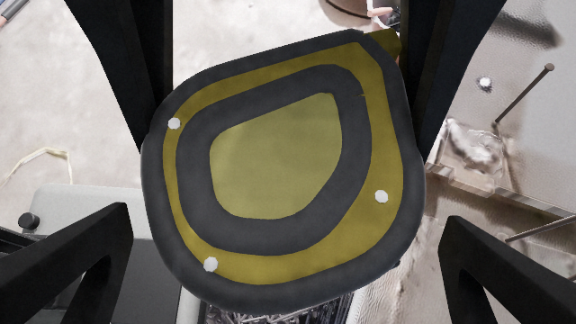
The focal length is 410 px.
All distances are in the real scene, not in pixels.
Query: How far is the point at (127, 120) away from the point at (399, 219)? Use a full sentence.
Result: Measured in 3D, the distance from the point at (127, 120) to the point at (399, 219) is 73 millimetres.
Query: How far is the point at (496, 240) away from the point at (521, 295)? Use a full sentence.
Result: Measured in 3D, the distance from the point at (496, 240) to the point at (521, 295) is 18 millimetres.
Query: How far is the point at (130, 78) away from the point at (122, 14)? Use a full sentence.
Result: Measured in 3D, the distance from the point at (130, 78) to the point at (122, 14) is 14 millimetres.
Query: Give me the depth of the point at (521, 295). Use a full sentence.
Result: The distance from the camera to the point at (521, 295) comes out to 79 millimetres.
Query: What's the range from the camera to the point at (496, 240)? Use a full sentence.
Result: The point at (496, 240) lies at roughly 95 millimetres from the camera.
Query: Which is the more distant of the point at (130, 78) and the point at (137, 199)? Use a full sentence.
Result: Measured from the camera, the farther of the point at (130, 78) and the point at (137, 199) is the point at (137, 199).
